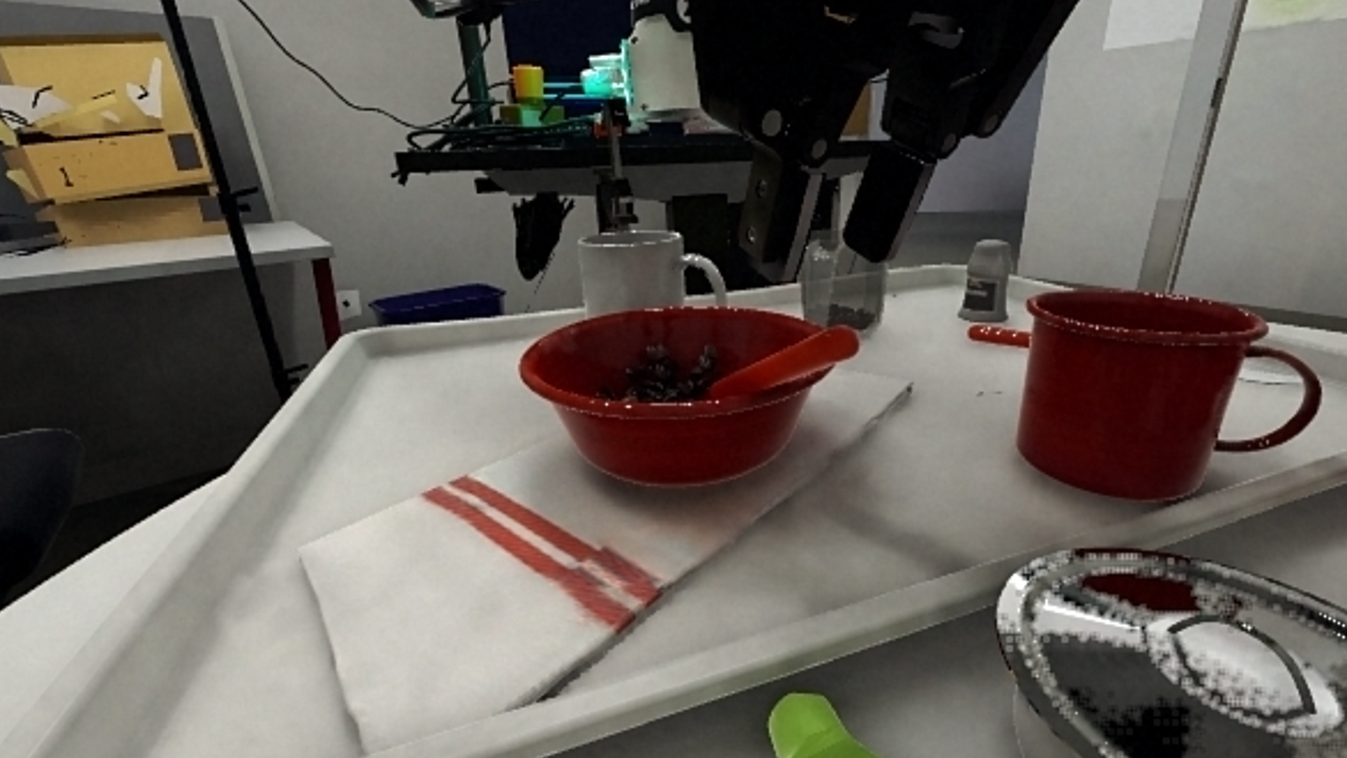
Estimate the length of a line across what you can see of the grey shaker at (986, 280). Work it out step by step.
Real size ≈ 7.4 cm
Edge pixels: (982, 322), (990, 239)
Size in pixels = √((990 - 982)² + (322 - 239)²) = 83 px
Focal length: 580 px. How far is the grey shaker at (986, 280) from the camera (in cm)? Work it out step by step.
Depth = focal length × real size / size in pixels = 580 × 7.4 / 83 = 51.7 cm
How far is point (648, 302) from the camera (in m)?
0.434
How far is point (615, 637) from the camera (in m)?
0.200
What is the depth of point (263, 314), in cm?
111.7
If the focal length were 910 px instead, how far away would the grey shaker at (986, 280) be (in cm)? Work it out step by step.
Depth = focal length × real size / size in pixels = 910 × 7.4 / 83 = 81.1 cm
